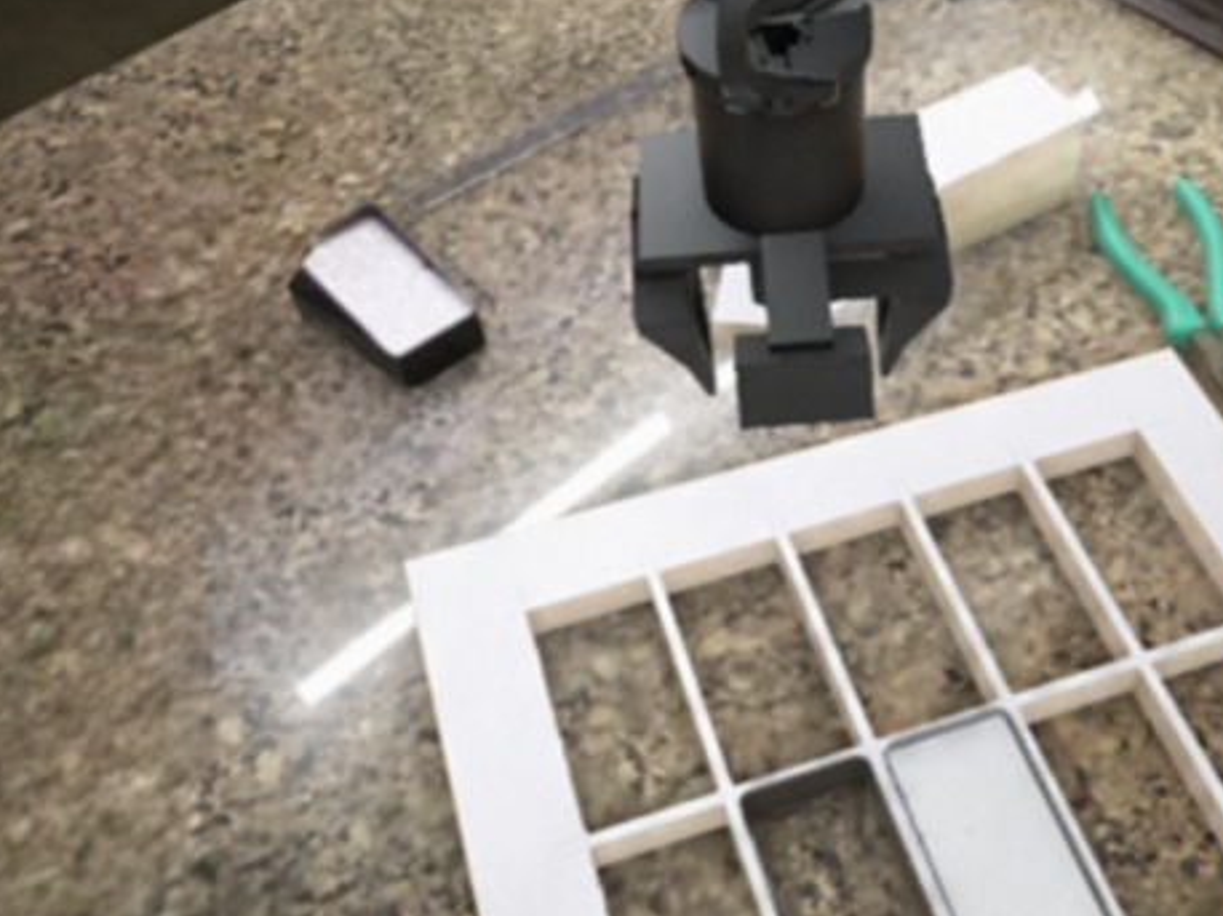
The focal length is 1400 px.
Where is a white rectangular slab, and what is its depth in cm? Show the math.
Position in the image: (1032, 911)
Edge pixels: (943, 881), (1059, 830)
Size in pixels = sqrt((1059 - 943)**2 + (881 - 830)**2) = 127 px
Real size ~ 4.8 cm
Distance = focal length * real size / size in pixels = 1400 * 4.8 / 127 = 52.9 cm
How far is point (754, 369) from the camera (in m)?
0.43
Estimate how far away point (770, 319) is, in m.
0.43
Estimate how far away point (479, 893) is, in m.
0.51
